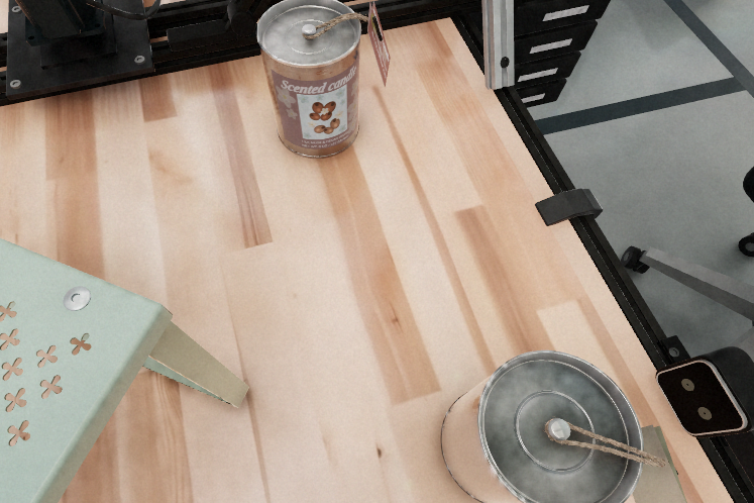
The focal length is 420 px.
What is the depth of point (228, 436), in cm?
28.0
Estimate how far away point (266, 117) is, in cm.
39.1
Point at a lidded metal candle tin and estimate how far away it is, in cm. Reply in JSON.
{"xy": [318, 131], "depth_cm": 34.3}
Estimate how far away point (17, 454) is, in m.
0.13
